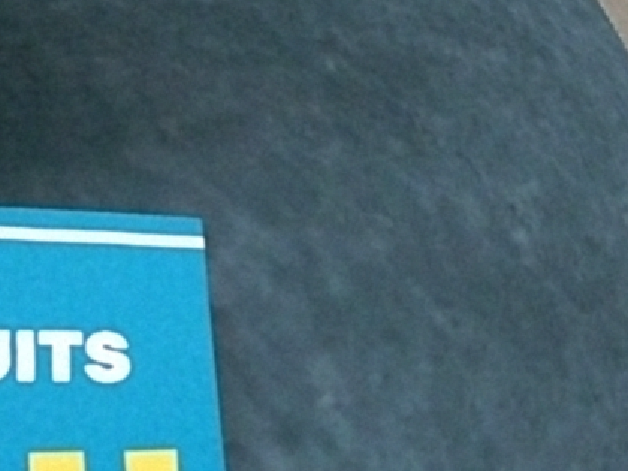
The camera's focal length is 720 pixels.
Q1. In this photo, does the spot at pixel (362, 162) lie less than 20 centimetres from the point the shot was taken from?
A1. No

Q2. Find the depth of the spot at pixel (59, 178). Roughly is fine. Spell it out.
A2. Twenty-five centimetres

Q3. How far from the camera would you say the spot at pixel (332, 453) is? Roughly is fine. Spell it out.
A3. Twenty-five centimetres

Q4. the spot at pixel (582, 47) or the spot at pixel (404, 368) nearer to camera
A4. The spot at pixel (404, 368)

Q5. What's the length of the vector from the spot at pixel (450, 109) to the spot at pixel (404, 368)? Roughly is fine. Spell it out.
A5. Fourteen centimetres

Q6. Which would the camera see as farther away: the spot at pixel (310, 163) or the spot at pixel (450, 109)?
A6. The spot at pixel (450, 109)

